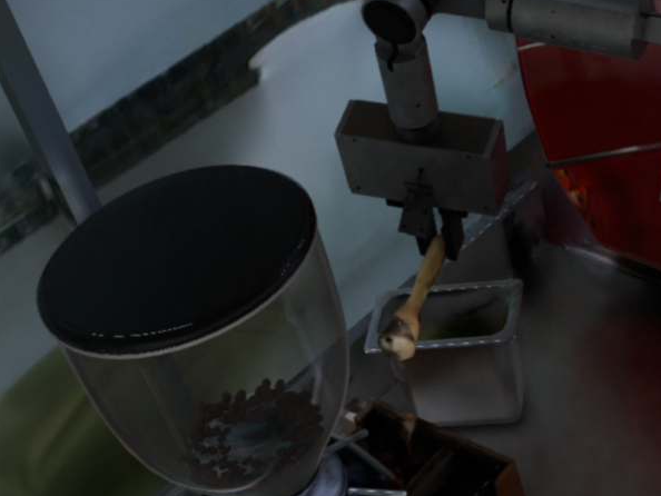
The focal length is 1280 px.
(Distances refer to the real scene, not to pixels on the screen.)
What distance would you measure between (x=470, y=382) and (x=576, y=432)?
13.7cm

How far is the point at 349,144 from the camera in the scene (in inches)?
44.09

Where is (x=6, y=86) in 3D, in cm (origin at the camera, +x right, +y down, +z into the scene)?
(-37.9, -19.0, 151.2)

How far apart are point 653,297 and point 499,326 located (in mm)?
240

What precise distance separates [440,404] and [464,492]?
0.151 m

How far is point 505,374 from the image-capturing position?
145.8 centimetres

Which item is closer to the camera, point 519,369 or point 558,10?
point 558,10

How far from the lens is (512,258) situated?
1.717 meters

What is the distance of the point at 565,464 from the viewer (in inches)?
56.76

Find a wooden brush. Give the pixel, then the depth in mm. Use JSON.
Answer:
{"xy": [403, 345], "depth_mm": 1144}

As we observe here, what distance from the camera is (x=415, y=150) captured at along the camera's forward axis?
109.5 cm

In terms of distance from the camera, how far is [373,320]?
4.895ft

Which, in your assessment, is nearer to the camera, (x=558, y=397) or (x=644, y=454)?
(x=644, y=454)

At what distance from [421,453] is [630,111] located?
451mm

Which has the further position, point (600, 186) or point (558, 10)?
point (600, 186)

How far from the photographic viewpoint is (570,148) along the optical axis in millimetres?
1539

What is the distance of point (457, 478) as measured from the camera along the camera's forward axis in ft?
4.628

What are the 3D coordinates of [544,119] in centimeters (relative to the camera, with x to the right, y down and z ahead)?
(26.1, -15.7, 154.0)
